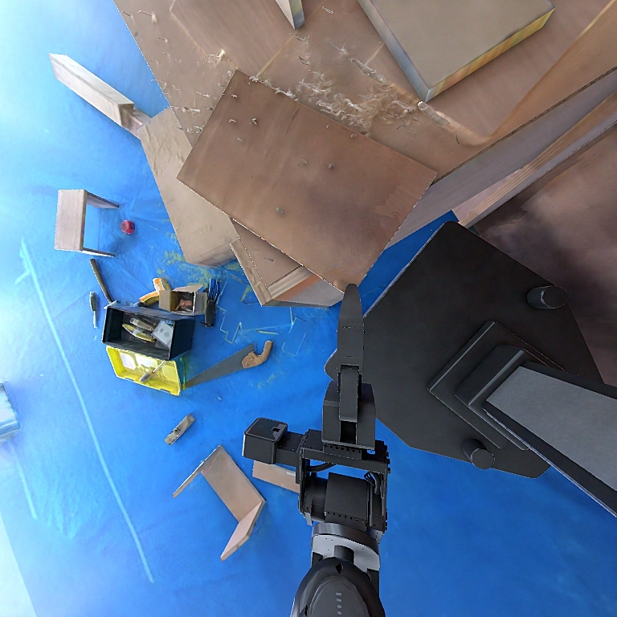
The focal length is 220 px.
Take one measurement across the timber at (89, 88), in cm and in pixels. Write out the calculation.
Physical size: about 13.9 cm
Opposite edges: (83, 97), (97, 77)
Size in the image = sqrt((97 - 83)^2 + (97 - 77)^2) = 24 px
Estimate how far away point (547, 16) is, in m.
0.220
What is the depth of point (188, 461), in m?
1.137
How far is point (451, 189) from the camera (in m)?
0.310
